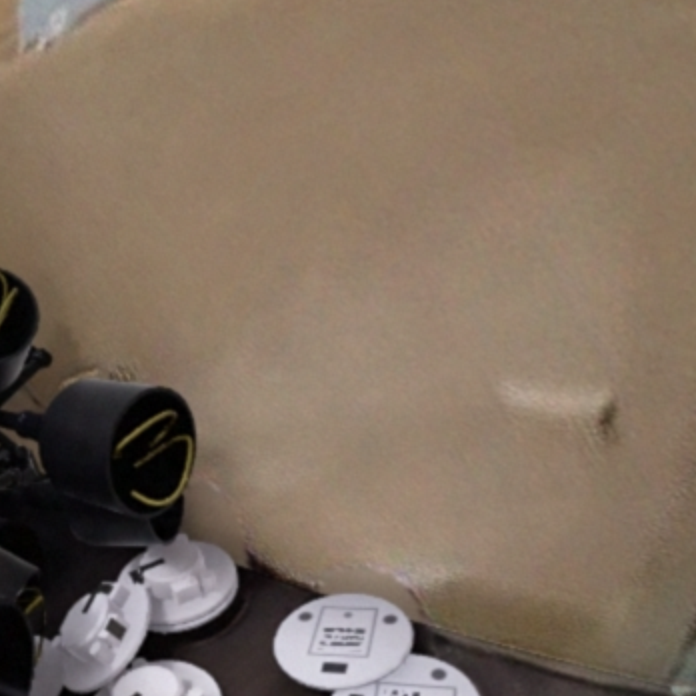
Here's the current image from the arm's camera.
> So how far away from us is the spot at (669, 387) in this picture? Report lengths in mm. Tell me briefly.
Roughly 112 millimeters.
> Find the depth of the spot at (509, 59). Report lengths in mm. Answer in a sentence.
I'd say 101 millimeters.
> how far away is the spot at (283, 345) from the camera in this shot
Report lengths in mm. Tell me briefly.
Close to 153 millimeters.
